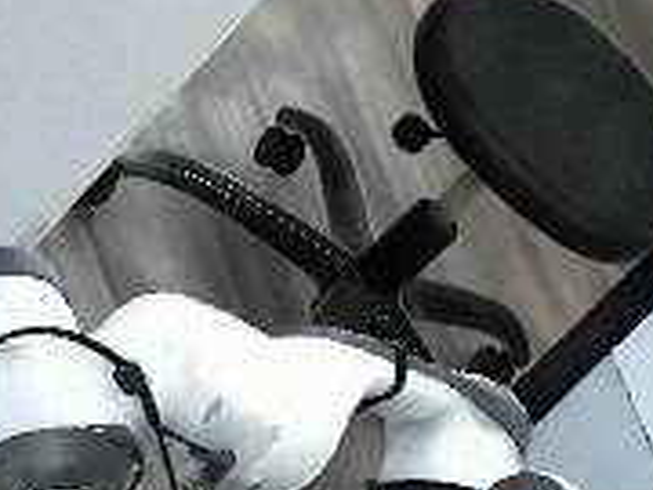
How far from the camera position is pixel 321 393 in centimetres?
402.0

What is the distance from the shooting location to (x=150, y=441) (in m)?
3.941

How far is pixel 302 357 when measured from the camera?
4.030 m

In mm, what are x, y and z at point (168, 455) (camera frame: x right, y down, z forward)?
(-102, 135, 3937)

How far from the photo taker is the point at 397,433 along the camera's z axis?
420.7cm

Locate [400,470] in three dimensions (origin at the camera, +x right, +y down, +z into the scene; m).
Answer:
(0.051, 0.154, 4.189)

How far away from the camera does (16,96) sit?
242.85 inches

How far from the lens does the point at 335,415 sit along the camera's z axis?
13.245 ft

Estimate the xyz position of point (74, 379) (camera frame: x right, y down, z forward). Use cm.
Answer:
(-16.1, 8.6, 391.0)

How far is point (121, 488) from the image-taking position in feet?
12.804

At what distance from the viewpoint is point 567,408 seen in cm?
459.4

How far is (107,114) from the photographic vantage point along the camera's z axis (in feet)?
20.496
